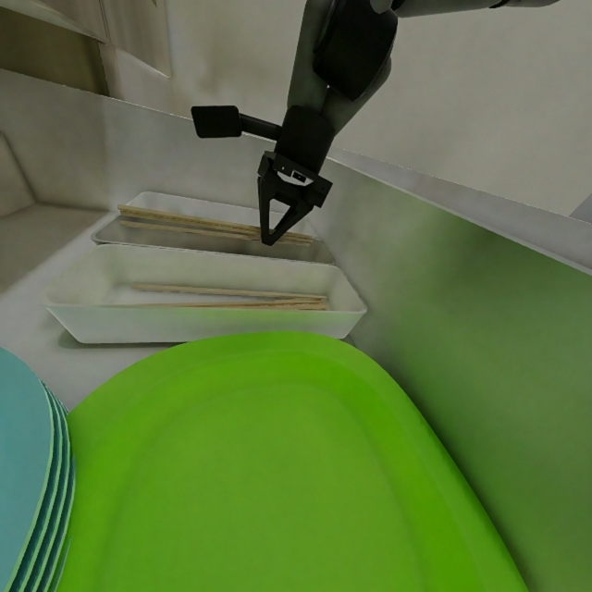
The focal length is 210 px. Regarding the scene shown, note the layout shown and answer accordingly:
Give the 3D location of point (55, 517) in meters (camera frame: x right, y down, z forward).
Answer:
(-0.092, 0.084, 0.080)

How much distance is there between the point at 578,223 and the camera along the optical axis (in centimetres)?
11.1

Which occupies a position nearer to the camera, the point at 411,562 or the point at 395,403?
the point at 411,562

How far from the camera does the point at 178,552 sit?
9.7cm

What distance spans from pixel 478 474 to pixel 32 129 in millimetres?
589

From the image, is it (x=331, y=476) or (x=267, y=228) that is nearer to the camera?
(x=331, y=476)

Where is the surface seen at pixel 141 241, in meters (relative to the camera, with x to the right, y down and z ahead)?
(-0.211, -0.074, 0.287)

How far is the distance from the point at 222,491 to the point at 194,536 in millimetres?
19

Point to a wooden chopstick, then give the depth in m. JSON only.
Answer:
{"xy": [232, 229], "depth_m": 0.267}

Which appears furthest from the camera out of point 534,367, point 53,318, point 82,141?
point 82,141

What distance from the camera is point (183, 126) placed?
1.024 ft

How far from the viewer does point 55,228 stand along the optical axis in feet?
0.95

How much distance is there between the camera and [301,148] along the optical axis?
0.700 ft

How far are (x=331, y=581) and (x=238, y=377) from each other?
0.11m

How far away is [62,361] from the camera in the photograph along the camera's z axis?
0.16 m

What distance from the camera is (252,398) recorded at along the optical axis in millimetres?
158

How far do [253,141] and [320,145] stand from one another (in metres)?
0.18

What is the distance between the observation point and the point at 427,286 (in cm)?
15.9
